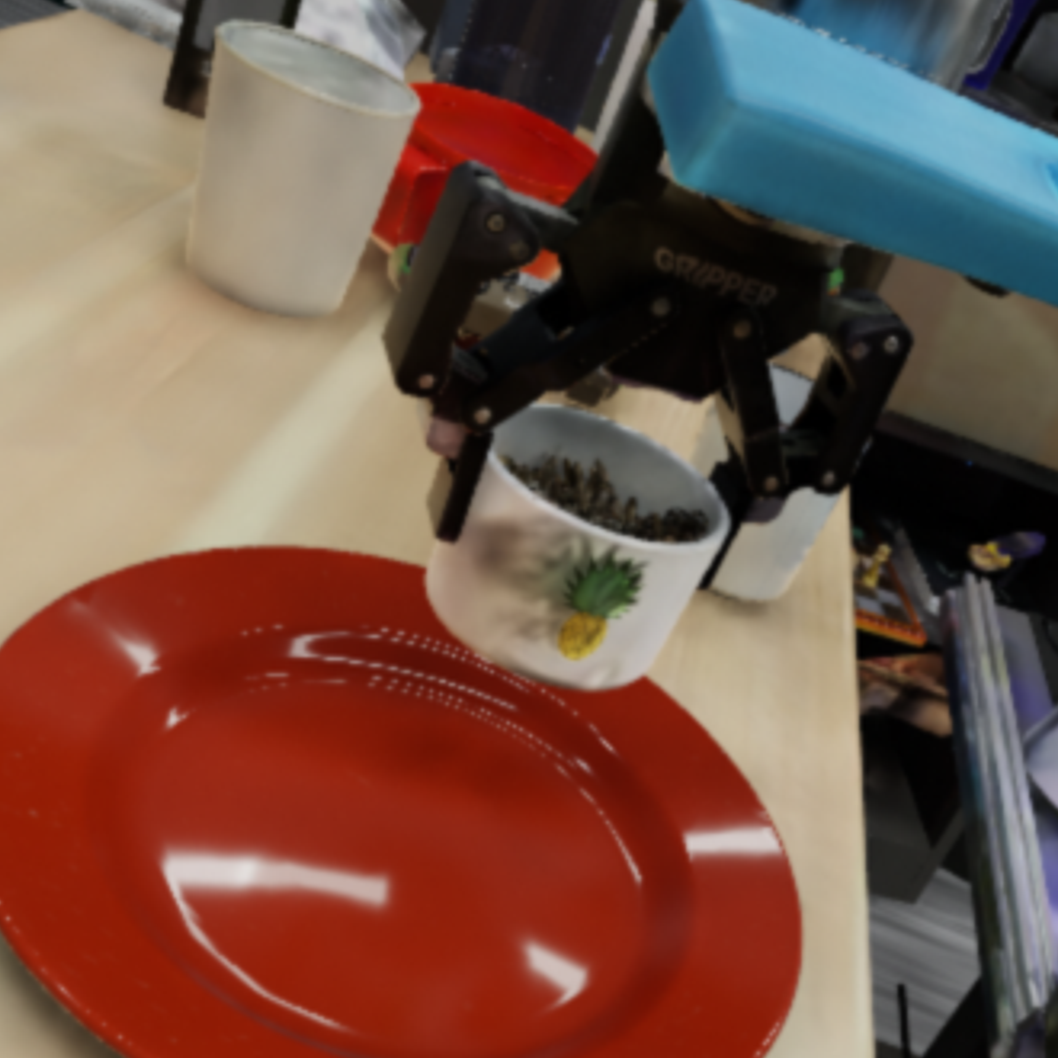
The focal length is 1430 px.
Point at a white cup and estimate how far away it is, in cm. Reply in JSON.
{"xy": [286, 206], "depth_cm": 68.6}
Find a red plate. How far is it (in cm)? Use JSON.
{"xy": [242, 751], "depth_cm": 45.2}
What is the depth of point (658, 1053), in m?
0.40
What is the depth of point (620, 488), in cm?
46.9
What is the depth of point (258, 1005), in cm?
37.8
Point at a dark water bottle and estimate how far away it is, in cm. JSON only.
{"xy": [572, 4], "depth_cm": 90.3}
